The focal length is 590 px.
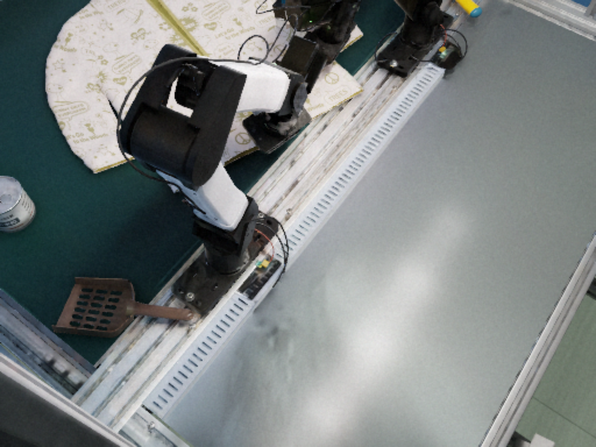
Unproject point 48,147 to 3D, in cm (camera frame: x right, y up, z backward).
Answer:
(-45.8, 14.0, -107.8)

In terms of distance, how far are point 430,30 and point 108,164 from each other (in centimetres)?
66.3

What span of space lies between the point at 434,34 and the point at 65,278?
2.788ft

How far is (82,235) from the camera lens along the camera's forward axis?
989mm

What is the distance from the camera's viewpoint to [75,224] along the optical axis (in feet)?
3.28

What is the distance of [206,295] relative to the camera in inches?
36.25

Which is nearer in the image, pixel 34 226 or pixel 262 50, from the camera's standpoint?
pixel 34 226

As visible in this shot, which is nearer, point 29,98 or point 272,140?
point 272,140

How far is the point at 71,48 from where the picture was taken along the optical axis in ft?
3.85

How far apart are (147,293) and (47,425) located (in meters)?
0.81

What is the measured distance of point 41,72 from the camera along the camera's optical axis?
116.6 cm

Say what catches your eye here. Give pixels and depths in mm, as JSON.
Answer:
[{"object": "brown slotted scoop", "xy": [120, 321], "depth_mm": 914}]

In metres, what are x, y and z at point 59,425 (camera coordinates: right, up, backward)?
(-0.063, -0.053, -0.156)

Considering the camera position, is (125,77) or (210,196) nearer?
(210,196)

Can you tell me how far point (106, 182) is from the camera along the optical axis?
3.418 ft

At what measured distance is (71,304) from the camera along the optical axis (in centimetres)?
92.7

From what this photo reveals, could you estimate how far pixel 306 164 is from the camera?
1.07 m

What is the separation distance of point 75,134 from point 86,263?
0.26 meters
